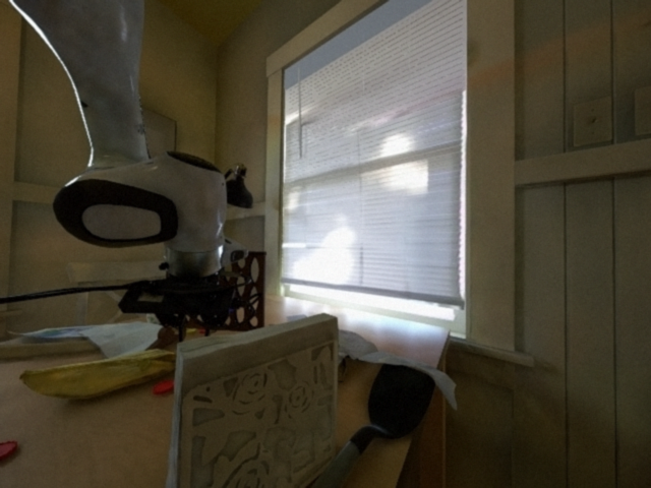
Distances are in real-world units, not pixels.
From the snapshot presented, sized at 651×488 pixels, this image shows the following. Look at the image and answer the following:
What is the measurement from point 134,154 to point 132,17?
175mm

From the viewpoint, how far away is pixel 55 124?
1.05m

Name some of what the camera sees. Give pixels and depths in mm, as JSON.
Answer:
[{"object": "white block", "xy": [301, 424], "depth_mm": 220}, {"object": "black utensil", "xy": [395, 387], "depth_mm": 344}, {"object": "white paper", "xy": [444, 381], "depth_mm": 399}, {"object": "book", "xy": [49, 340], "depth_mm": 506}]

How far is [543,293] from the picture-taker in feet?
1.97

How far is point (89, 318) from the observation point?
1.15 m

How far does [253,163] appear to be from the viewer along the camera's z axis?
1391 millimetres

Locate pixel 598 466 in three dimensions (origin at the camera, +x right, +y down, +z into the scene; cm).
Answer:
(68.8, 56.0, 53.6)

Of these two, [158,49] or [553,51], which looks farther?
[158,49]

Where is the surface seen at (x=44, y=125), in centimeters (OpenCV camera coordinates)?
(-135.4, -57.1, 102.5)

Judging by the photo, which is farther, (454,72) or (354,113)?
(354,113)

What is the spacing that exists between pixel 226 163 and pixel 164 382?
1.54 m

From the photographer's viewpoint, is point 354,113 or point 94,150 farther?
point 354,113

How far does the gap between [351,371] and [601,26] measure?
106.5 centimetres

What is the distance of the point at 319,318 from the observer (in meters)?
0.26

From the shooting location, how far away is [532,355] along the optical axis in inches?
24.04

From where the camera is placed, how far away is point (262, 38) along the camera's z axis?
136.9cm

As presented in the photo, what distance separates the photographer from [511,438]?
0.64 meters

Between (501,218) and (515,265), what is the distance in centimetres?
14.8
